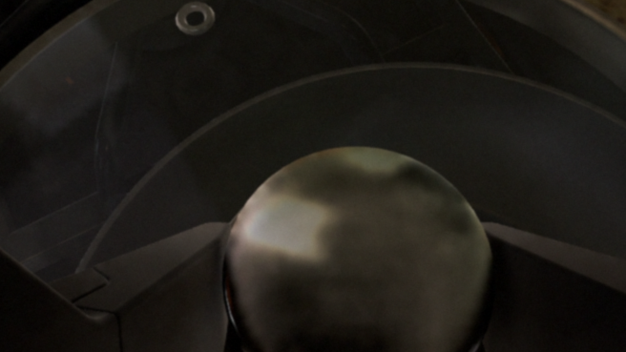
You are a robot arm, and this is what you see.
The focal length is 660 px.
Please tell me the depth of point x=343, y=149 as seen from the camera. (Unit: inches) 3.9
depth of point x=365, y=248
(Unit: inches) 3.6
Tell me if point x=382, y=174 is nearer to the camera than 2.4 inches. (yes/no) no
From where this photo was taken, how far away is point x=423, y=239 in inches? 3.6
